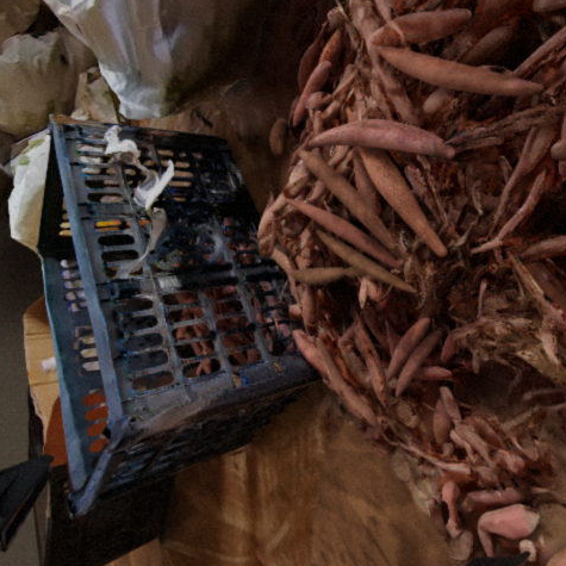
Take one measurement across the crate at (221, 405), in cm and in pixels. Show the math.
Real size ≈ 55.7 cm
Edge pixels: (156, 128), (197, 464)
Size in the image = √((197 - 156)² + (464 - 128)²) = 338 px
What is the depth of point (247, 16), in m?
0.652
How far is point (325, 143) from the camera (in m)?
0.368
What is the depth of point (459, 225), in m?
0.328
